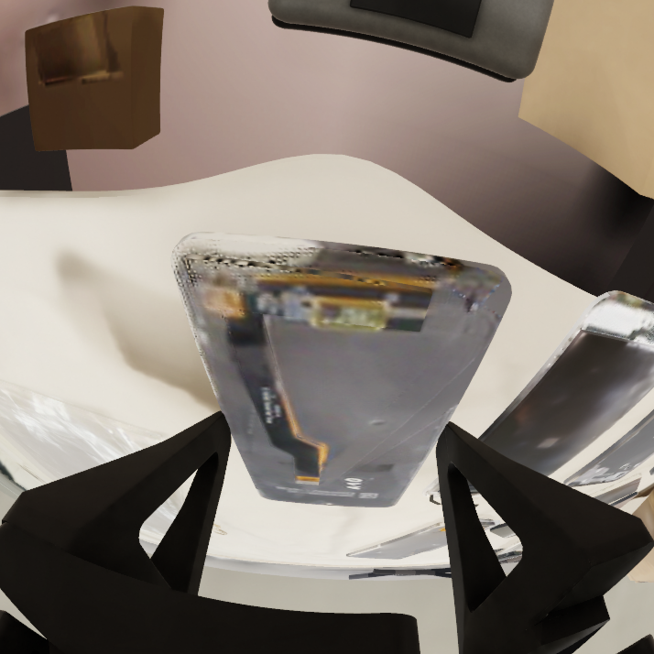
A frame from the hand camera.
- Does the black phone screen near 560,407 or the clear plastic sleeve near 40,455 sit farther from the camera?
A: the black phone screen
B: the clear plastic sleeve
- B
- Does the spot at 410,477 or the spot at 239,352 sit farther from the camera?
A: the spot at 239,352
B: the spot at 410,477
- B
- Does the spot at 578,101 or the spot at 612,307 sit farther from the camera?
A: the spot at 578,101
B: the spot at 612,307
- A
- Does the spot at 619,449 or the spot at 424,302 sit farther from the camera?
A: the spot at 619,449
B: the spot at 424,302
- A
